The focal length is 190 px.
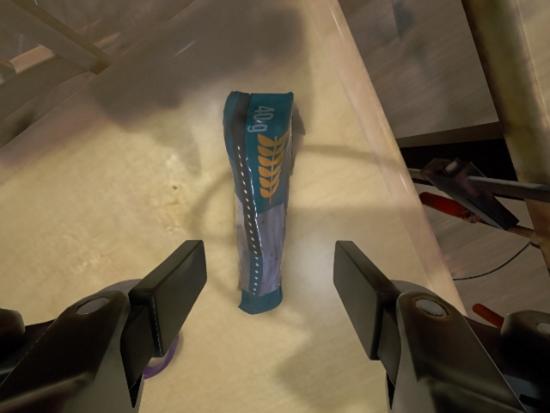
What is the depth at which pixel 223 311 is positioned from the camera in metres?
0.170

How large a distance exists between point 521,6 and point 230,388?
35.6 cm

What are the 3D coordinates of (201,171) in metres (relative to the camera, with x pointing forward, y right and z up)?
(0.141, -0.054, 0.026)

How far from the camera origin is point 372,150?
0.138 metres

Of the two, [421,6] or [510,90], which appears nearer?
[510,90]

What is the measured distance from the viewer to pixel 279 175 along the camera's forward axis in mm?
124

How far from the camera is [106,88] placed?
0.127 meters

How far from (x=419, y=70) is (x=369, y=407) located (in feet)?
3.657

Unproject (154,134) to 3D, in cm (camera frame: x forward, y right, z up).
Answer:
(13.4, -8.5, 5.0)

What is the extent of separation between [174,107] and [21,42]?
128.6 centimetres

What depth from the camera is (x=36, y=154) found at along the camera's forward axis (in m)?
0.137

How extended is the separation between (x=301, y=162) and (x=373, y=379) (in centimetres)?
22.6

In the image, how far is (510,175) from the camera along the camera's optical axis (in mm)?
208

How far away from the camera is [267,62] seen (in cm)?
12.5

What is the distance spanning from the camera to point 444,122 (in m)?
0.858

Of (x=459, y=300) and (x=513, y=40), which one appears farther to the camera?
(x=459, y=300)
